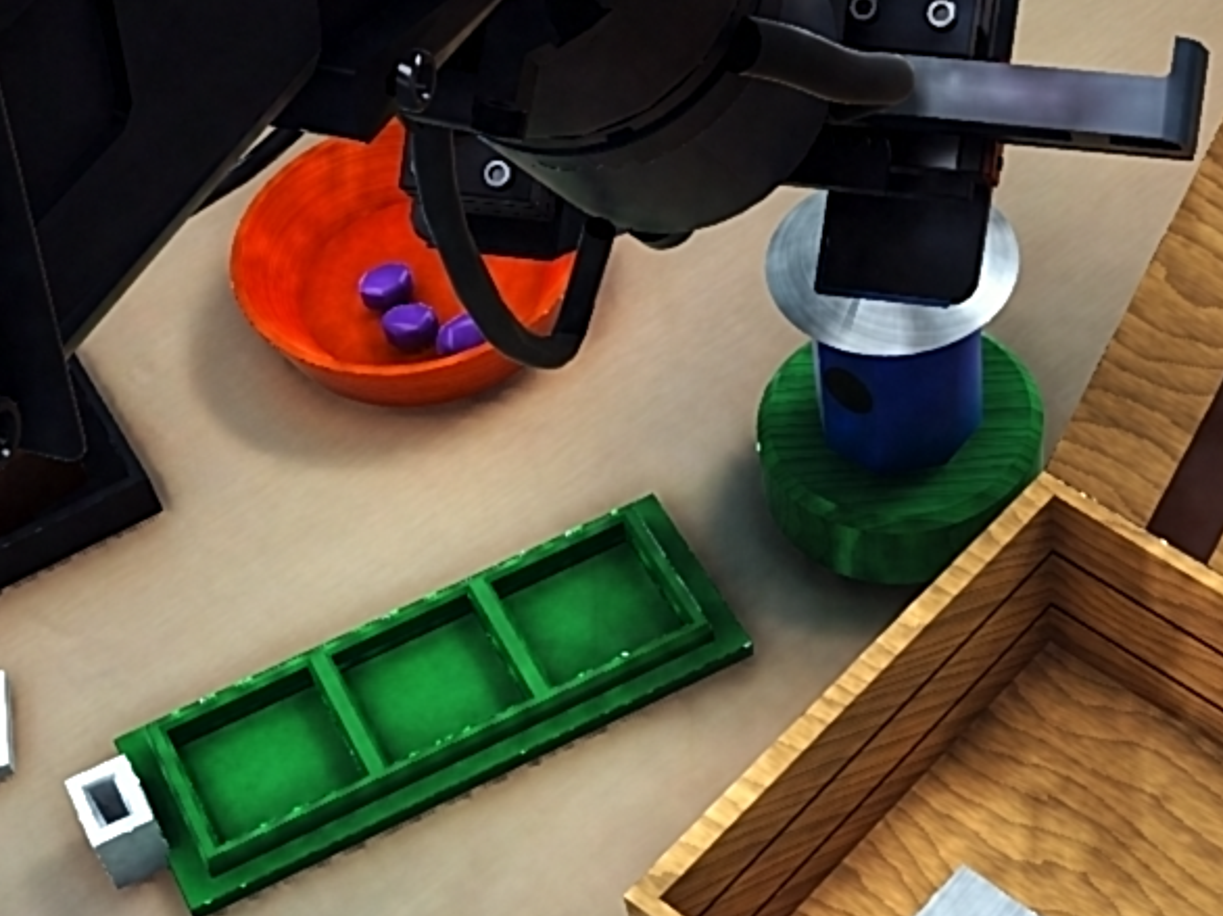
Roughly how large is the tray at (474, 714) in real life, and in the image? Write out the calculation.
Physical size ≈ 15.7 cm
Opposite edges: (98, 857), (703, 568)
Apparent size = √((703 − 98)² + (857 − 568)²) = 670 px
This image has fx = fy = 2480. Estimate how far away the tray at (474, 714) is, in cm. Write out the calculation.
Depth = focal length × physical size / apparent size = 2480 × 15.7 / 670 = 58.1 cm
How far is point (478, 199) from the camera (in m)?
0.43
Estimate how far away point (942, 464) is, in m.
0.59
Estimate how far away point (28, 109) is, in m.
0.20
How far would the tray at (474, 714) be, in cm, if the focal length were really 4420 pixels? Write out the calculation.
Depth = focal length × physical size / apparent size = 4420 × 15.7 / 670 = 103.6 cm
